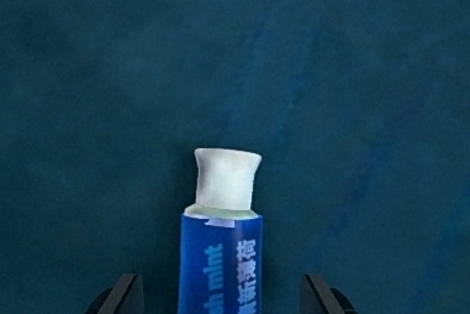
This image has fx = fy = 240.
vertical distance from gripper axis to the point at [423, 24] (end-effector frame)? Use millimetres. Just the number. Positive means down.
-126
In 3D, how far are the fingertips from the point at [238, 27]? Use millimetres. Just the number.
140
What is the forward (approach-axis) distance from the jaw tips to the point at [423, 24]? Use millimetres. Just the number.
65
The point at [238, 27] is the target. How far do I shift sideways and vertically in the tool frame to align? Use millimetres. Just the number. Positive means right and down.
(10, -124)
